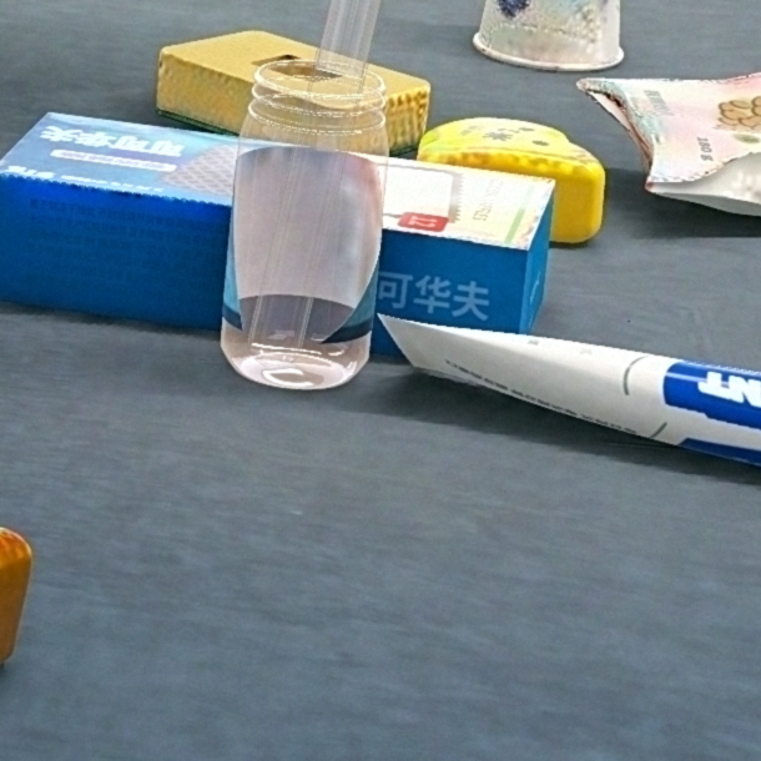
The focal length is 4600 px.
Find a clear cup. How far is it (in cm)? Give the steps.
Position in the image: (333, 159)
Endpoints: (291, 388), (318, 93)
Apparent size = sqrt((318 - 291)^2 + (388 - 93)^2) = 296 px
Physical size ≈ 11.5 cm
Depth = focal length * physical size / apparent size = 4600 * 11.5 / 296 = 178.7 cm
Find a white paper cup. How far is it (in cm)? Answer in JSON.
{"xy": [525, 16], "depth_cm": 222.1}
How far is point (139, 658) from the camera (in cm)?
147.7
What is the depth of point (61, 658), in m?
1.471
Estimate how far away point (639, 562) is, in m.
1.602
